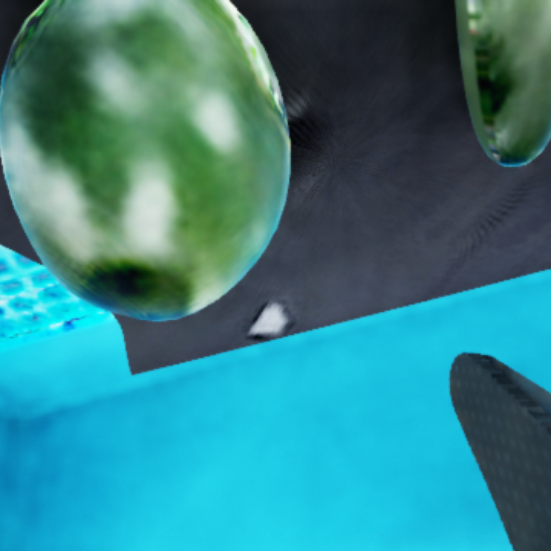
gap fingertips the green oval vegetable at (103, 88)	4.4 cm.
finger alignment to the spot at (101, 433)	Left by 2.9 cm, down by 12.2 cm.
